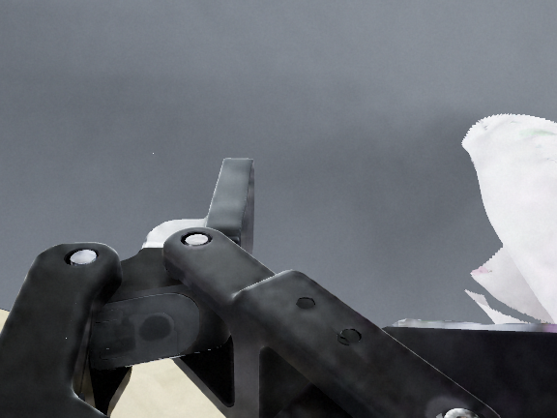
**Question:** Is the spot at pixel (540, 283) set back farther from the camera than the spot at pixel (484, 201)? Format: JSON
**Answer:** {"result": false}

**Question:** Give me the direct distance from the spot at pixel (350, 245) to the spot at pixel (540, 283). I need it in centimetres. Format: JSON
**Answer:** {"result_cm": 23.2}

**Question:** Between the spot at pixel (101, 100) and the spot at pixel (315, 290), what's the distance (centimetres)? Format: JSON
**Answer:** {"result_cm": 40.3}

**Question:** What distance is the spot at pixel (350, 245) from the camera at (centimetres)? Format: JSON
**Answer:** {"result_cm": 51.4}

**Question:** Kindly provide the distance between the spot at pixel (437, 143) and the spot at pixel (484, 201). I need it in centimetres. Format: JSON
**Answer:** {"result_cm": 13.2}

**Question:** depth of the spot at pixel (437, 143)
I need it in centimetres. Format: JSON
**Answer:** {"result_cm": 46.8}

